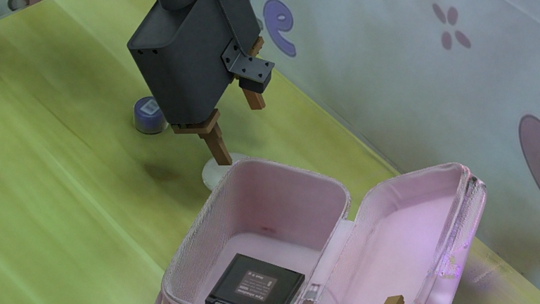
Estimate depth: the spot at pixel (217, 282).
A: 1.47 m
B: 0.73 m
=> A
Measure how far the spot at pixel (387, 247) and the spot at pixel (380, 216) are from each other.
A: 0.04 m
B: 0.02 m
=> A
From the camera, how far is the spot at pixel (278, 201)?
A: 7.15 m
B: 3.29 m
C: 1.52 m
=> C
